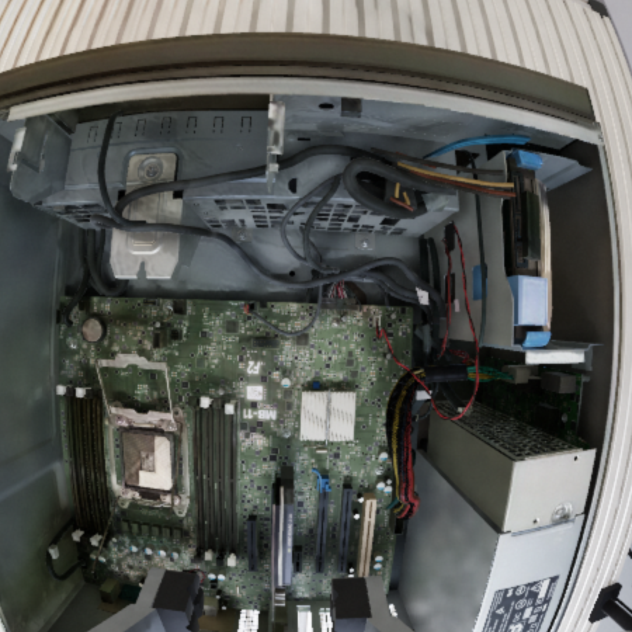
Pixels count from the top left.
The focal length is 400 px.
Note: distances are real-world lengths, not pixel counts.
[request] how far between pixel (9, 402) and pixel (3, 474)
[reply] 5.7 cm
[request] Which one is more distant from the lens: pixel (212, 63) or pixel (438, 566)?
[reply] pixel (438, 566)
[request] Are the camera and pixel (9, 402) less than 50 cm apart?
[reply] yes
